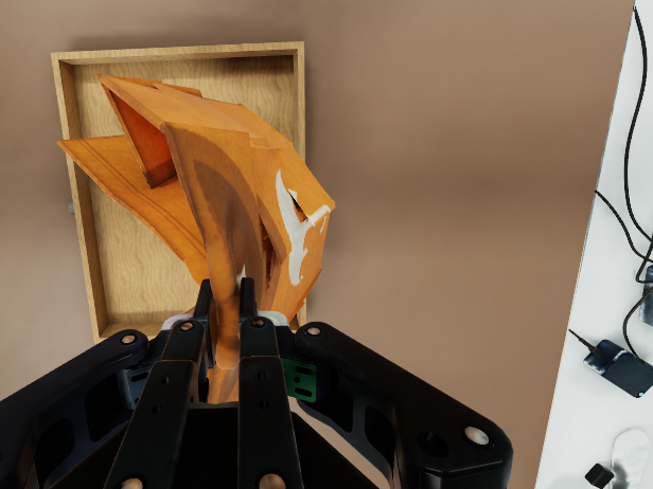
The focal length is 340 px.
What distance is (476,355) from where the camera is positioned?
0.637 meters

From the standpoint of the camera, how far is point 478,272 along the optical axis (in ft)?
1.920

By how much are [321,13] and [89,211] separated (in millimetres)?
400

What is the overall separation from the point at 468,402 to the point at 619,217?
13.91 inches

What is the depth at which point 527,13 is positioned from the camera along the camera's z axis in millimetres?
467

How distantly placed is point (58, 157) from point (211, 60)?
245mm

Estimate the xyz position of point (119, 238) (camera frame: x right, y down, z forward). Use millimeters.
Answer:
(-298, -10, 426)

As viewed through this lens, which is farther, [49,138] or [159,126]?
[49,138]

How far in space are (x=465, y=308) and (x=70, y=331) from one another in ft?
1.975

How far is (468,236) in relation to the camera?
1.837ft

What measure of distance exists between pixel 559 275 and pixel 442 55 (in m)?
0.372

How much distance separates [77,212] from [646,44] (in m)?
0.767

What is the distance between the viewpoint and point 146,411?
0.076 metres

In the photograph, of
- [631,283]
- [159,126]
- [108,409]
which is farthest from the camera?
[631,283]

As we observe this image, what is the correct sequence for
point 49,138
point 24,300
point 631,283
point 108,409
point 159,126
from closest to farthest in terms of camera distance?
point 108,409 < point 159,126 < point 49,138 < point 24,300 < point 631,283

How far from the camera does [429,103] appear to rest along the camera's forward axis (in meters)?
0.476

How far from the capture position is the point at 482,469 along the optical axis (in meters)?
0.083

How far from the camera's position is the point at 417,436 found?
0.283 feet

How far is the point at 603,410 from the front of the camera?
733 millimetres

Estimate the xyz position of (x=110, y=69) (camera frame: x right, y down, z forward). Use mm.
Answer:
(-276, -225, 349)

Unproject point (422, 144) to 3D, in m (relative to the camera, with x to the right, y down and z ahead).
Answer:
(0.116, -0.145, 0.494)
